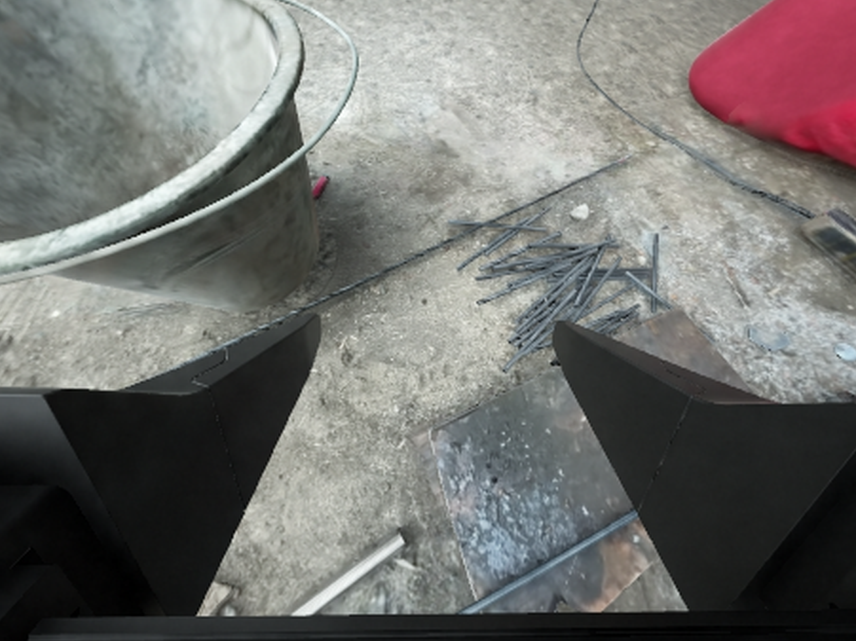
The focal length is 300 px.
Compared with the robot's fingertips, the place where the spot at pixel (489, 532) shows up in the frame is lower.
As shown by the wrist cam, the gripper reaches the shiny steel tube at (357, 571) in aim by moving down.
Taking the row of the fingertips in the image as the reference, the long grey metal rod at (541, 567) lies below it.
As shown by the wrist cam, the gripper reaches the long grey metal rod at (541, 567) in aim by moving down.
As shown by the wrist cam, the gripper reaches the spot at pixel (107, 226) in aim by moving up.
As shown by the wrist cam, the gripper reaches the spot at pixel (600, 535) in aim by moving down.
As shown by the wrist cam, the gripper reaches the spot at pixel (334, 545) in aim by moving down.
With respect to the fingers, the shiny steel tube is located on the left.
